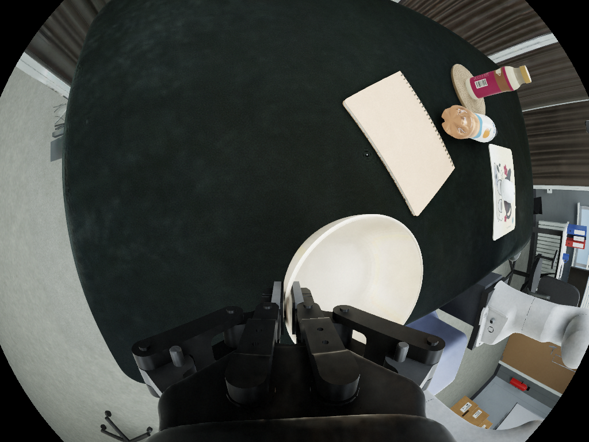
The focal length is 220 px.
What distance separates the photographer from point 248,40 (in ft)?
0.789

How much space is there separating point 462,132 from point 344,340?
0.411 meters

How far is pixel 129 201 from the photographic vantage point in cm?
22.5

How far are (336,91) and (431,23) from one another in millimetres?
444

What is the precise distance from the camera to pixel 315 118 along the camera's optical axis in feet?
0.908

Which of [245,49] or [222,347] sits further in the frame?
[245,49]

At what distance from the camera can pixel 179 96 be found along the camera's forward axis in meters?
0.228

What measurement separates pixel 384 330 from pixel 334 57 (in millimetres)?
361

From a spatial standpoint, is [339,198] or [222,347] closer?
[222,347]

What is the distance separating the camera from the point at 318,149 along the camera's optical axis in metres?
0.282

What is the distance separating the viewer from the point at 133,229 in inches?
9.04

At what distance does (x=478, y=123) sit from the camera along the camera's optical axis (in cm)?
29.4

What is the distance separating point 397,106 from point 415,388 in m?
0.373

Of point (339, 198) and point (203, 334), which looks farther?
point (339, 198)

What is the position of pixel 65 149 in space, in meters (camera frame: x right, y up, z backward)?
(-0.338, 0.106, -0.184)

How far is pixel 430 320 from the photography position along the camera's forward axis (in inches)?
20.94

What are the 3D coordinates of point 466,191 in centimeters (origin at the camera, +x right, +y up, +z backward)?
(37.3, 6.4, -37.3)
